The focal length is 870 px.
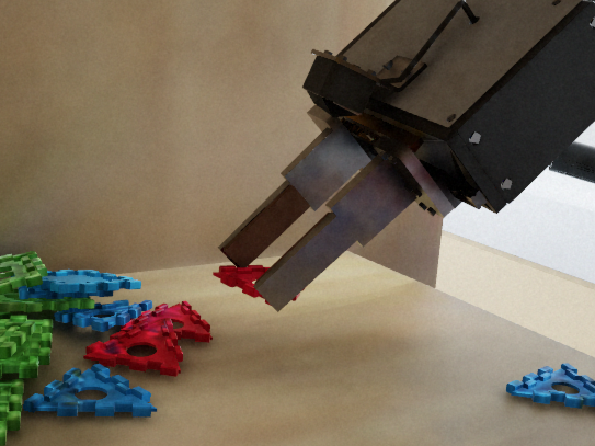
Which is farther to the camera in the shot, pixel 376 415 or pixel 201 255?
pixel 201 255

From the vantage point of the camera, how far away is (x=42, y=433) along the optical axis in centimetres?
33.1

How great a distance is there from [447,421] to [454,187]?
0.100m

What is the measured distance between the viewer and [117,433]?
13.24 inches

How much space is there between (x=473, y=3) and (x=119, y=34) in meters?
0.202

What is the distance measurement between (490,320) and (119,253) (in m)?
0.224

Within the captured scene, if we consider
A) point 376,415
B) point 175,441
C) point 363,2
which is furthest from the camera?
point 363,2

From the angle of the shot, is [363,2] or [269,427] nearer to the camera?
[269,427]

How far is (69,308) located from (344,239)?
0.517ft

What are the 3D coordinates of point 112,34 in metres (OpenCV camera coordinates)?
(-0.104, -0.106, 0.490)

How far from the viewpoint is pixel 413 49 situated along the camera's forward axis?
1.350 ft

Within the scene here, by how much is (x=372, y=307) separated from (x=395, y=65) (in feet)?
0.525

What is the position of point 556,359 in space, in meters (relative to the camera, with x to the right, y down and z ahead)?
(0.135, 0.072, 0.454)

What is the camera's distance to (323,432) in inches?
13.87

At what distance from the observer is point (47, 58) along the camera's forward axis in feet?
1.548

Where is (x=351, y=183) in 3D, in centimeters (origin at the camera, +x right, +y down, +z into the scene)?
(2.3, -1.7, 37.9)

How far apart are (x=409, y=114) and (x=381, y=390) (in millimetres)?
126

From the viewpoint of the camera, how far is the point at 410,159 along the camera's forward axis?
1.177ft

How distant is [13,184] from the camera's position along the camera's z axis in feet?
1.566

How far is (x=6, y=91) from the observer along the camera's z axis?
46.3 cm

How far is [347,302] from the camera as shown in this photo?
1.683 ft

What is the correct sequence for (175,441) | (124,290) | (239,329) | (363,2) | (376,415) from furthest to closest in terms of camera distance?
1. (363,2)
2. (124,290)
3. (239,329)
4. (376,415)
5. (175,441)

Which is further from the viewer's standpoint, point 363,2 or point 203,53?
point 363,2
